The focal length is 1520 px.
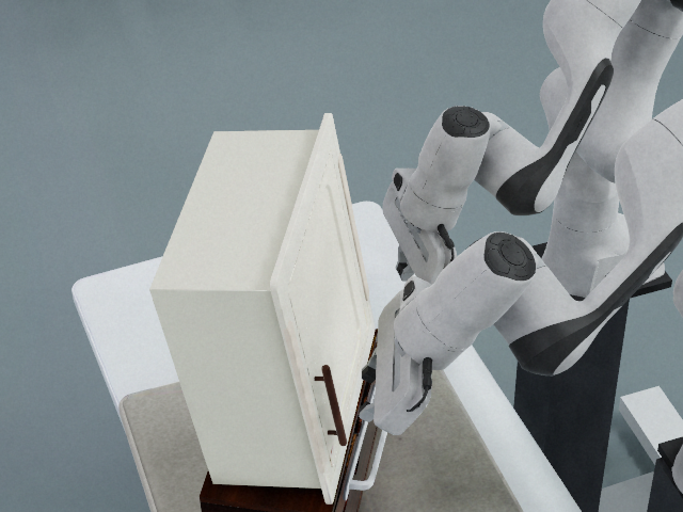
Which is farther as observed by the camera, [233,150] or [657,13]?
[657,13]

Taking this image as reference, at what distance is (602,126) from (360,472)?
0.671 m

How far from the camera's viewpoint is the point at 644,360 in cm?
372.4

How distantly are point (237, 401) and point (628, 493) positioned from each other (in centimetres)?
165.9

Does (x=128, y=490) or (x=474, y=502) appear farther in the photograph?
(x=128, y=490)

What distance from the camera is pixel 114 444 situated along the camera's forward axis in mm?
3557

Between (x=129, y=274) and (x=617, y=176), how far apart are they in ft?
3.781

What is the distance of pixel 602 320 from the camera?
181.9cm

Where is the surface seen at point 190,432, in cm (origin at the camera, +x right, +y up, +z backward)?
(-23.8, -27.8, -238.7)

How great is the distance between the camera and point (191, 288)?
1797mm

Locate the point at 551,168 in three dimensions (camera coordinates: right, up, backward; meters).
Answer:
(0.303, 0.127, -2.187)

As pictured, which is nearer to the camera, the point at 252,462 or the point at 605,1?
the point at 252,462

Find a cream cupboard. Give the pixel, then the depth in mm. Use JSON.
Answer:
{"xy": [284, 353], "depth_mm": 1839}

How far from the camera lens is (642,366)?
370.8 centimetres

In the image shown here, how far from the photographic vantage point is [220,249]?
1.844 metres

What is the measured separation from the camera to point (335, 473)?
201.7cm

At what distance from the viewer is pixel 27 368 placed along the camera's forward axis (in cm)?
374.7

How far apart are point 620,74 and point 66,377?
6.028 feet
